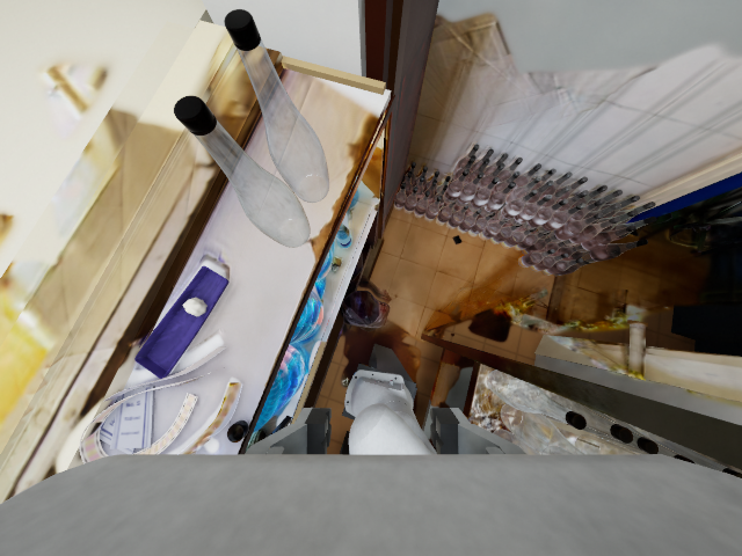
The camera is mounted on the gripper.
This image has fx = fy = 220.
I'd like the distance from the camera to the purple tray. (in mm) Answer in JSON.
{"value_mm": 457}
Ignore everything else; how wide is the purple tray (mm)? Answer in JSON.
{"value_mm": 78}
